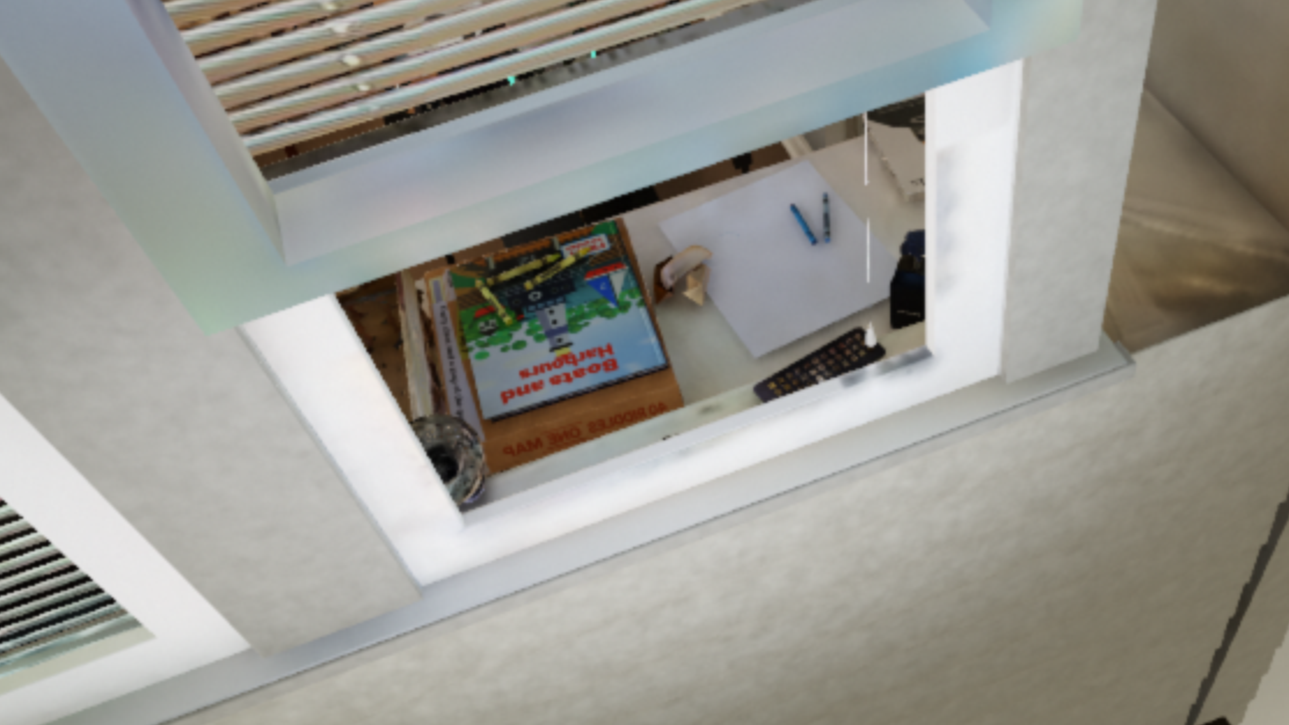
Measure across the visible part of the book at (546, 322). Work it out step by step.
Real size ≈ 20.2 cm
Opposite edges: (468, 346), (641, 294)
Size in pixels = √((641 - 468)² + (346 - 294)²) = 181 px
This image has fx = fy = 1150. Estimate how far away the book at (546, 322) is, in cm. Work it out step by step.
Depth = focal length · real size / size in pixels = 1150 · 20.2 / 181 = 128.3 cm
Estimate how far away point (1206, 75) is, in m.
1.371
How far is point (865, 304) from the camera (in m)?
1.331
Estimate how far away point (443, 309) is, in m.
1.339
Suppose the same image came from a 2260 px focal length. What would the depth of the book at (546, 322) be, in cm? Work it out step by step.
Depth = focal length · real size / size in pixels = 2260 · 20.2 / 181 = 252.2 cm
